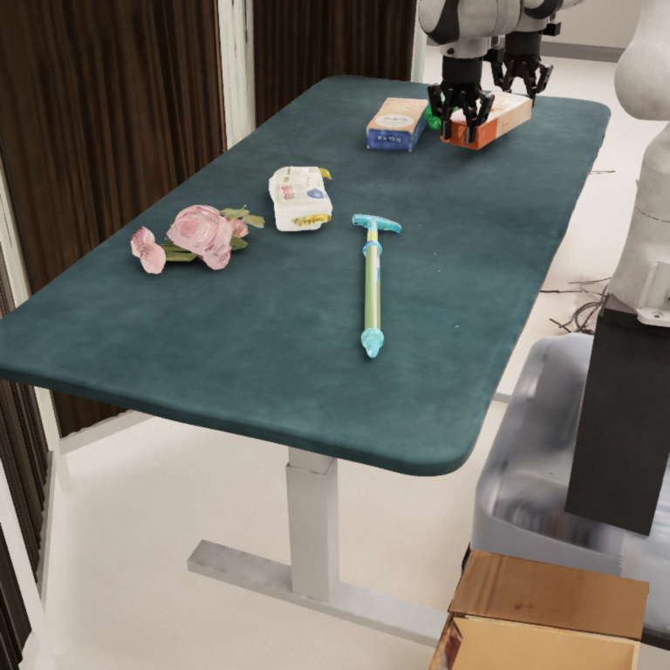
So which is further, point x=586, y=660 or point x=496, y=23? Point x=496, y=23.
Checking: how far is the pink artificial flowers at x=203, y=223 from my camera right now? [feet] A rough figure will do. Approx. 5ft.
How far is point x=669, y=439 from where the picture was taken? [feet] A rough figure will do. Approx. 4ft.
